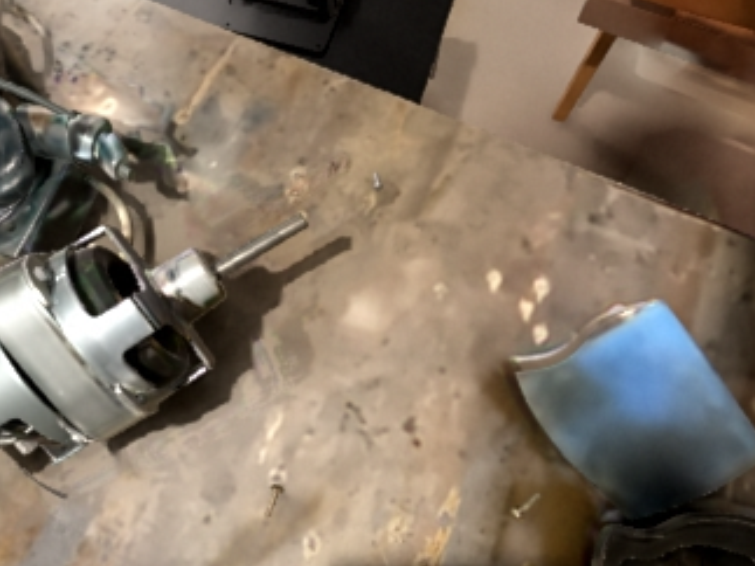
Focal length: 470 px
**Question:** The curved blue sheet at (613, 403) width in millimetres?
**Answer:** 82

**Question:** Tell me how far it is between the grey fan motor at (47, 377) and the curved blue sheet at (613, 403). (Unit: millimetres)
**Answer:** 232

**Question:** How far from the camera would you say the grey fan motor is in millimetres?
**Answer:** 165

